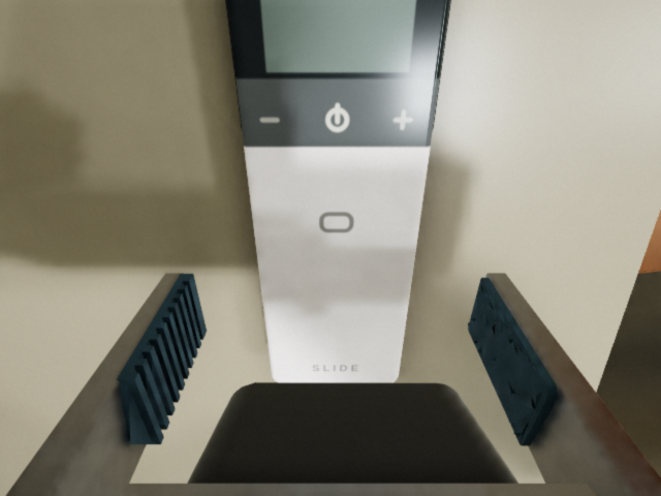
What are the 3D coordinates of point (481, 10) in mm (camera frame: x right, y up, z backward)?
(44, 69, -108)

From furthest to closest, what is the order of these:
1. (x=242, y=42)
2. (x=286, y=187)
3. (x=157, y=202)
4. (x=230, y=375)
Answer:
(x=230, y=375) → (x=157, y=202) → (x=286, y=187) → (x=242, y=42)

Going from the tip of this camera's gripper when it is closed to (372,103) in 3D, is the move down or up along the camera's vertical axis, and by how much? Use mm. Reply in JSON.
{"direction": "up", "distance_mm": 58}

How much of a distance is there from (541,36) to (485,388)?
16.1 centimetres

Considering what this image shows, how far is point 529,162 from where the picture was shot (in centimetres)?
13.1

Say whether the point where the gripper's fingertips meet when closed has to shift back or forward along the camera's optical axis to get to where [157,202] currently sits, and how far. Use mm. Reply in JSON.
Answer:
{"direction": "forward", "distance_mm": 19}

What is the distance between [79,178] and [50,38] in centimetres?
4.5

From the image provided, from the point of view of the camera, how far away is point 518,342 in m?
0.092

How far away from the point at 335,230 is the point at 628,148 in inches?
4.18

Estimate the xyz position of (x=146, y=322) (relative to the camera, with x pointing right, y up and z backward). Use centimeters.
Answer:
(-4.8, -1.9, -9.5)

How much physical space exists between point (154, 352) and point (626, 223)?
0.558 feet

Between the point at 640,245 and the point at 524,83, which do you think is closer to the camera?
the point at 524,83

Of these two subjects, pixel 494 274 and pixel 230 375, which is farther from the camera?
pixel 230 375

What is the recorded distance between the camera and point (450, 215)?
0.142 metres

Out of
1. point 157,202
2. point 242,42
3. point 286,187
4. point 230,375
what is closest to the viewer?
point 242,42

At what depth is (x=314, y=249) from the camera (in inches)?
5.00

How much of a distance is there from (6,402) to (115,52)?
0.201 m

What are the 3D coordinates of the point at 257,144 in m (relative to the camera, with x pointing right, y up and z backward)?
(-0.021, 0.030, -0.108)

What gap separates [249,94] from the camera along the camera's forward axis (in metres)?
0.101

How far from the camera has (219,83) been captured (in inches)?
4.65

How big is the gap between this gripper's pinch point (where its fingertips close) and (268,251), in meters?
0.030

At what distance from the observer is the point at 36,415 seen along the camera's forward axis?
8.14 inches

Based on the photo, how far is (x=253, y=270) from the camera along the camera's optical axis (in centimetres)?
15.5

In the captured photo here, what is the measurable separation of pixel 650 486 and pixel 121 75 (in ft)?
0.532

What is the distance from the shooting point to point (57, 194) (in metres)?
0.138

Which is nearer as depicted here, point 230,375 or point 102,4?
point 102,4

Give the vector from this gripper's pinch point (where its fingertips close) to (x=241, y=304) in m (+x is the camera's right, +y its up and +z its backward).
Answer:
(-0.041, -0.007, -0.045)
